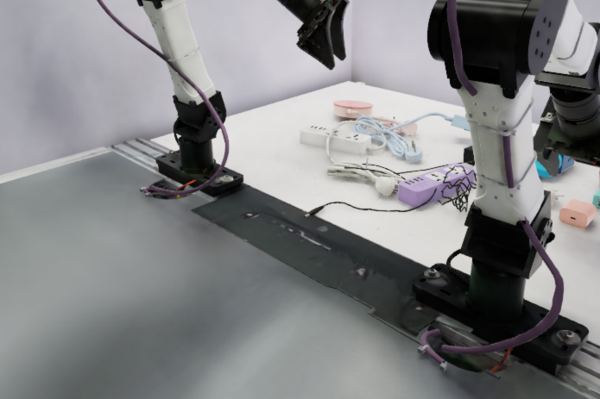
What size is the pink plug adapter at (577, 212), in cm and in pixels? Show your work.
Physical size ≈ 5.2 cm
Opposite edges: (562, 208), (593, 218)
Size in the image = √((593 - 562)² + (218 - 208)²) = 33 px
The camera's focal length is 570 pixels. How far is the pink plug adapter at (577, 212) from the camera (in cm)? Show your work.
Distance = focal length × physical size / size in the image = 570 × 5.2 / 33 = 89.8 cm
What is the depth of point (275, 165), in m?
1.157
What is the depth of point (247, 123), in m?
1.406
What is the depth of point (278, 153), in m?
1.218
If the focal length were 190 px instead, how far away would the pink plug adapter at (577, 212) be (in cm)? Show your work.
Distance = focal length × physical size / size in the image = 190 × 5.2 / 33 = 29.9 cm
